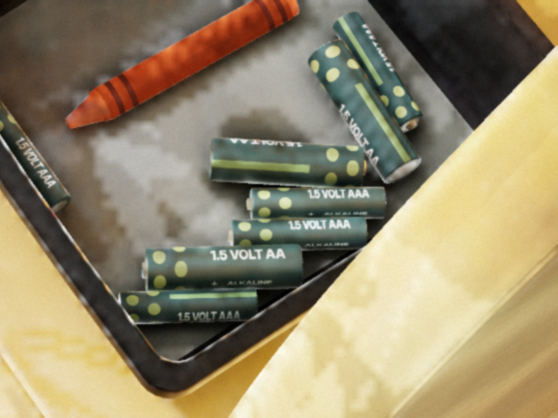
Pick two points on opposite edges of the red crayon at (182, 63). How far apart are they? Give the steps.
Real size: about 1.2 cm
Edges: (172, 45), (189, 76)
Apparent size = sqrt((189 - 172)^2 + (76 - 45)^2) = 35 px
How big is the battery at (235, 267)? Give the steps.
Real size: about 5.1 cm
Edges: (141, 270), (303, 265)
Apparent size = sqrt((303 - 141)^2 + (270 - 265)^2) = 162 px
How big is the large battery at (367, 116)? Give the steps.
Real size: about 5.1 cm
Edges: (321, 45), (405, 175)
Apparent size = sqrt((405 - 321)^2 + (175 - 45)^2) = 155 px
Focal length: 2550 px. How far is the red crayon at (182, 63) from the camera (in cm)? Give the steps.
Depth = focal length * real size / apparent size = 2550 * 1.2 / 35 = 87.4 cm
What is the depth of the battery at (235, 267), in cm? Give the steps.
Depth = focal length * real size / apparent size = 2550 * 5.1 / 162 = 80.3 cm
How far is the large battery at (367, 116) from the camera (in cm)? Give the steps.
Depth = focal length * real size / apparent size = 2550 * 5.1 / 155 = 83.9 cm
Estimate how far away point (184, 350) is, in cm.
80.4
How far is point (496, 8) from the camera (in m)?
0.810
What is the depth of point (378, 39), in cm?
85.3
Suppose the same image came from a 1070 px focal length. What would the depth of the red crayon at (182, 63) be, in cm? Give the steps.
Depth = focal length * real size / apparent size = 1070 * 1.2 / 35 = 36.7 cm
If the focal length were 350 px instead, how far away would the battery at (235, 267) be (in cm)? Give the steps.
Depth = focal length * real size / apparent size = 350 * 5.1 / 162 = 11.0 cm
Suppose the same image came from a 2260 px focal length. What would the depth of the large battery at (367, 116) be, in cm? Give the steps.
Depth = focal length * real size / apparent size = 2260 * 5.1 / 155 = 74.4 cm
